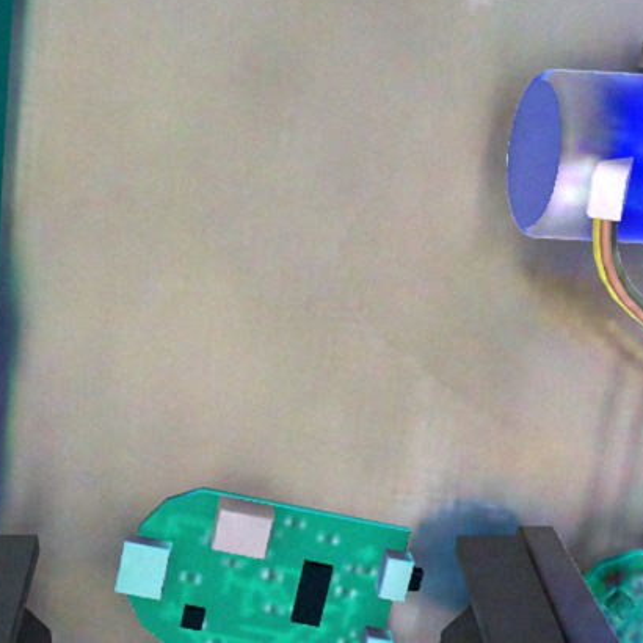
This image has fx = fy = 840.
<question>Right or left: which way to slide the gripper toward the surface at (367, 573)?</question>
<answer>Right.</answer>
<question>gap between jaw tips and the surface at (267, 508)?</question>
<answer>0.8cm.</answer>
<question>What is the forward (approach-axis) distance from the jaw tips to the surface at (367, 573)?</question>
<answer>0.6cm.</answer>
